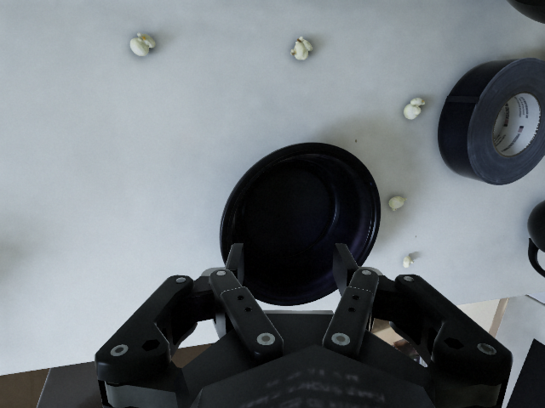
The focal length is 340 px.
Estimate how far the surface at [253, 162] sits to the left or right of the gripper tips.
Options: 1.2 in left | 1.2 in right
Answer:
1.2 in left
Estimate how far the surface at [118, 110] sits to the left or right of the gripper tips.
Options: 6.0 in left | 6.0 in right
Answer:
6.0 in left
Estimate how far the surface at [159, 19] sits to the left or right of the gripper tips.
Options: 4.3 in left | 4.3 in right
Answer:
4.3 in left
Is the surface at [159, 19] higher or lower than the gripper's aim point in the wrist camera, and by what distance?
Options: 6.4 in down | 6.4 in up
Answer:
6.4 in up
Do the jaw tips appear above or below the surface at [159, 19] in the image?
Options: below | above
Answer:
below
